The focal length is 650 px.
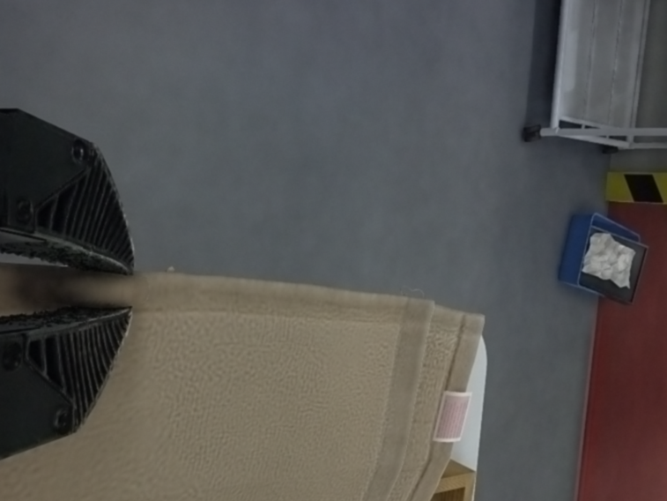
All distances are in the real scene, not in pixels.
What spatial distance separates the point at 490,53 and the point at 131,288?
1.54 metres

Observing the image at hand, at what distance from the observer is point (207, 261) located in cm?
117.8

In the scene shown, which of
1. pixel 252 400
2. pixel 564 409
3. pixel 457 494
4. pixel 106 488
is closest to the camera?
pixel 106 488

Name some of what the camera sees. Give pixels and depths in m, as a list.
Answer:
- rack [600, 94]: 1.754 m
- blue bin [574, 258]: 1.830 m
- paper [604, 265]: 1.845 m

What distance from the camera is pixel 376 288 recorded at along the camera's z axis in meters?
1.44

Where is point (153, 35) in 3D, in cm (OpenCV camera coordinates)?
(-29.7, -35.5, 107.2)

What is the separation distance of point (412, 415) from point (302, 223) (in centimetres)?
98.8

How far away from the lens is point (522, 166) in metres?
1.71

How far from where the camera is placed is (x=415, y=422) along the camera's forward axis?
1.085ft

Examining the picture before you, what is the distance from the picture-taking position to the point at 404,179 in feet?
4.78

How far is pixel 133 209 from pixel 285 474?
2.873 feet

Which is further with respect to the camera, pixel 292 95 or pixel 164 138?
pixel 292 95

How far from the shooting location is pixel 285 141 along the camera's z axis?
1252 mm

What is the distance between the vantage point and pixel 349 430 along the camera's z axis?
30.2cm

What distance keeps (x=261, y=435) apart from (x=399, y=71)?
124.4cm

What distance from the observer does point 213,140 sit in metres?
1.16

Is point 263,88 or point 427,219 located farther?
point 427,219

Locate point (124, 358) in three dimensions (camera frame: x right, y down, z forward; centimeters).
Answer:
(-7.2, 3.7, 22.3)
